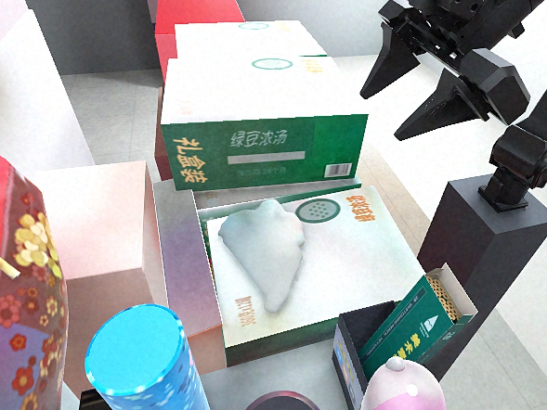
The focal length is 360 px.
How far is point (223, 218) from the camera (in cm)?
53.6
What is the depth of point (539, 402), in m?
1.670
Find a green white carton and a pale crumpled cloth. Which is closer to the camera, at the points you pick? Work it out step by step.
Green white carton: at (225, 98), depth ~ 53.1 cm
Pale crumpled cloth: at (264, 244), depth ~ 47.5 cm
Depths: 47.5 < 53.1
Closer to the camera: pale crumpled cloth
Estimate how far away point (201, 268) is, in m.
0.457
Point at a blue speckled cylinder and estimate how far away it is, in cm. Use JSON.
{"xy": [140, 389], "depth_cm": 23.5}
